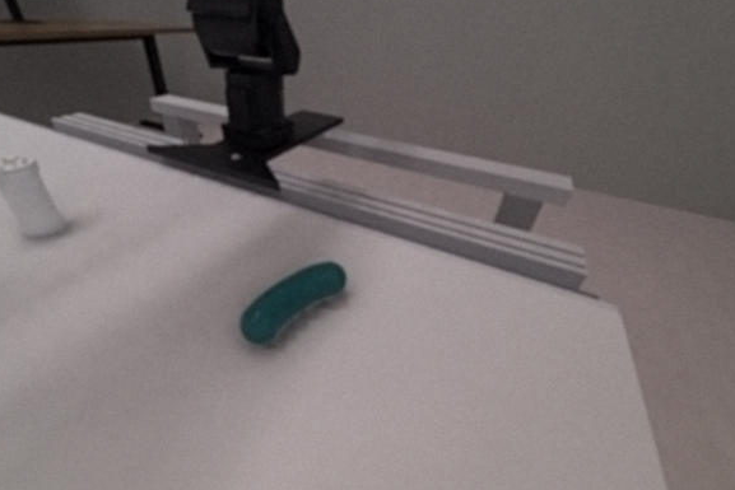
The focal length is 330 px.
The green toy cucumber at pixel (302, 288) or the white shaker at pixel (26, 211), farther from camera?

white shaker

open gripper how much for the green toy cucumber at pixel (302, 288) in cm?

2.3

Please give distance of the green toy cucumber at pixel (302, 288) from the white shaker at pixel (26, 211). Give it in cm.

21.7

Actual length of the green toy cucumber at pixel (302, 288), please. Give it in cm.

7.1

